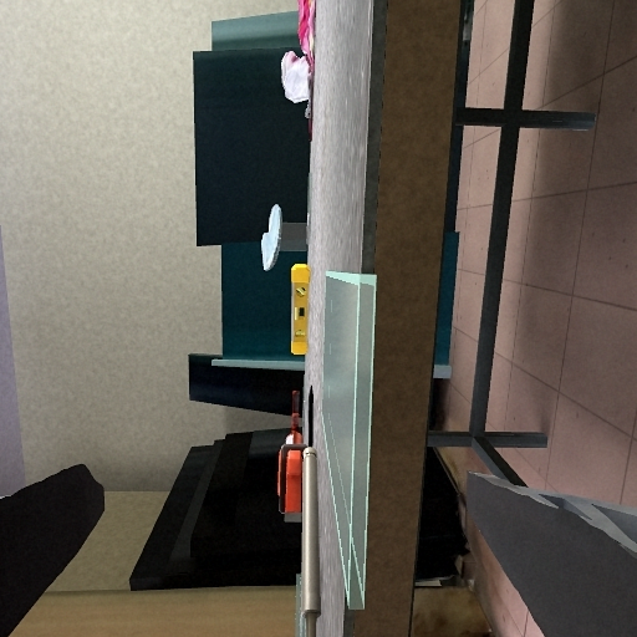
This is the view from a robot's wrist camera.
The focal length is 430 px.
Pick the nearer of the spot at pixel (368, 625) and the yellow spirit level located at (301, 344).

The spot at pixel (368, 625), it seems.

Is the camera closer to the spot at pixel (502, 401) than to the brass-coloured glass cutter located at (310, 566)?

no

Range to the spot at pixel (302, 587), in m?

Somewhere near 0.300 m.

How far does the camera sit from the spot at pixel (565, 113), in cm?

Looks like 117.7 cm.

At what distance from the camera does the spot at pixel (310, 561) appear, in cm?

Depth: 31.2 cm.

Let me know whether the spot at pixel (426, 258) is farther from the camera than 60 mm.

yes

